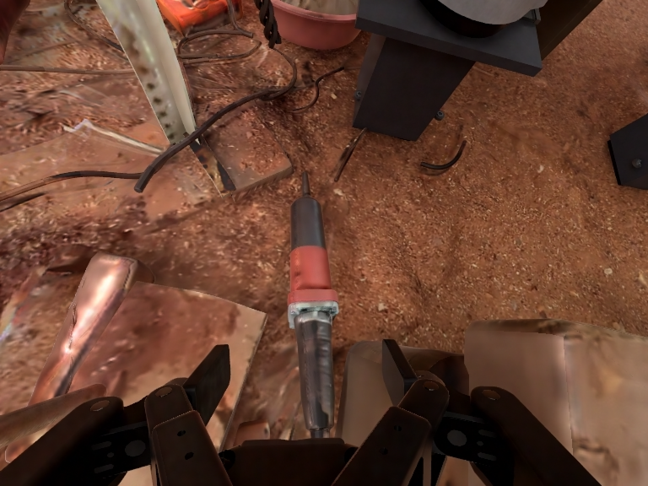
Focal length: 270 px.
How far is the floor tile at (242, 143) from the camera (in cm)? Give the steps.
Real size ≈ 14.3 cm
Edge pixels: (227, 113), (265, 187)
Size in pixels = √((265 - 227)² + (187 - 113)²) = 83 px
Depth = focal length × real size / size in pixels = 270 × 14.3 / 83 = 46.5 cm
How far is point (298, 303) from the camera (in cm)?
31.0
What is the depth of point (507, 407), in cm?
8.5
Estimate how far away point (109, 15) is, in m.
0.24
